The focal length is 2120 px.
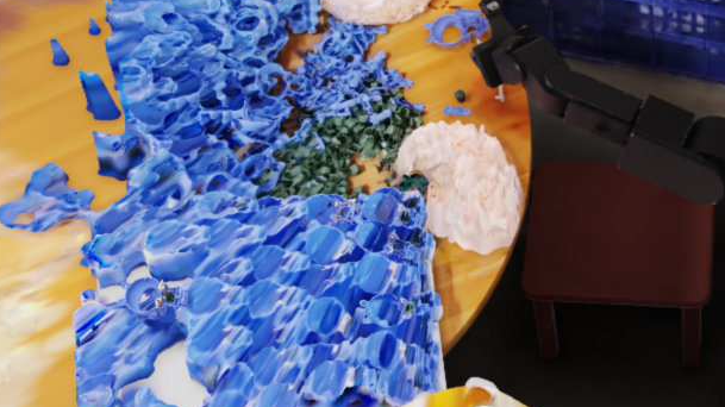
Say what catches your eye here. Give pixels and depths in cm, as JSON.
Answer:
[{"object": "low stool", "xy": [597, 243], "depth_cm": 382.7}]

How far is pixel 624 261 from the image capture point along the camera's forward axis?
12.469ft

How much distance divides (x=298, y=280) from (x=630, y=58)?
1.351 meters

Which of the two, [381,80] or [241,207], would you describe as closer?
[241,207]

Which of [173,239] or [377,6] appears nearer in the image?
[173,239]

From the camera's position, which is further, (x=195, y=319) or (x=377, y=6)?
(x=377, y=6)

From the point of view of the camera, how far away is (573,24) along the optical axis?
14.133 feet

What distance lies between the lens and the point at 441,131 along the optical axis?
134.08 inches

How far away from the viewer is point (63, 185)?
137.85 inches

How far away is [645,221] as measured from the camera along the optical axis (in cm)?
383.5

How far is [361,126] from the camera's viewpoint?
346.0 cm

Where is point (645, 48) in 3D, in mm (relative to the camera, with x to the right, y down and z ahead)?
(575, -315, 4294)

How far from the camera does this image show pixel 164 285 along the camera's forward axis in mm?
3219

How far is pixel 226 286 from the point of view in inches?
126.51

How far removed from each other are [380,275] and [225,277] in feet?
0.774

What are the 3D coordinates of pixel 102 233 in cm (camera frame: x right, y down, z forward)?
(-41.9, 4.9, 344.3)

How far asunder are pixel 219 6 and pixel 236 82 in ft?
0.421

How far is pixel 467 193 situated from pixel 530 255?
20.66 inches
